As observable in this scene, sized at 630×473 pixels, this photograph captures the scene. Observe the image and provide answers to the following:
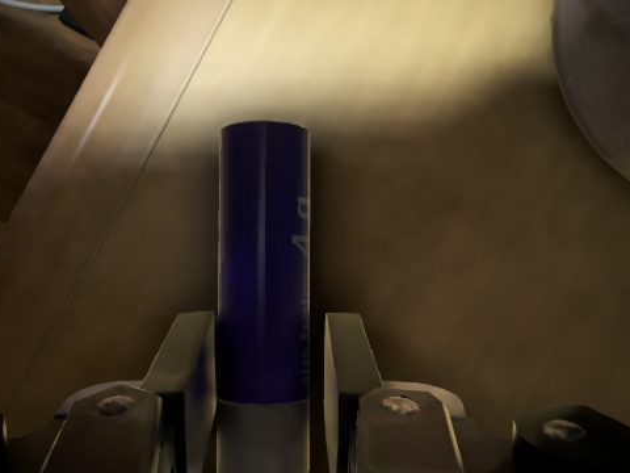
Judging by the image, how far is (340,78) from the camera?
13.4 cm

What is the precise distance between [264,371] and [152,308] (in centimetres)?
3.2

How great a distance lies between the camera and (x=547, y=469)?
0.071m

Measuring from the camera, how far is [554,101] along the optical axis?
136 mm

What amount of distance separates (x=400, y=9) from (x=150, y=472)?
0.109 meters

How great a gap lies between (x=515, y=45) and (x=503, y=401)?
0.250ft

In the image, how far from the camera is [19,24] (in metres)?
0.908

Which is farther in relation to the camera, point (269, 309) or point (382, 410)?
point (269, 309)

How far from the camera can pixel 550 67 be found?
5.37 inches

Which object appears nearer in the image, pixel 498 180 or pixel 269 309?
pixel 269 309

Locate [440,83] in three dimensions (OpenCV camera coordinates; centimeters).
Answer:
(2.7, -3.3, 13.5)

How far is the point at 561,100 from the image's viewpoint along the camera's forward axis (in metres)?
0.136

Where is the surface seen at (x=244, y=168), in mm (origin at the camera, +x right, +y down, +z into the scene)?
(-13, -13, 114)

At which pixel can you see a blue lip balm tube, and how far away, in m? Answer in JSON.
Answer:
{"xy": [261, 220], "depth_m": 0.113}

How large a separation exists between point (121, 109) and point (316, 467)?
86mm

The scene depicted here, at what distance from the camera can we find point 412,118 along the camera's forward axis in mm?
134

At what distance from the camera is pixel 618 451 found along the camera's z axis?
0.071 meters
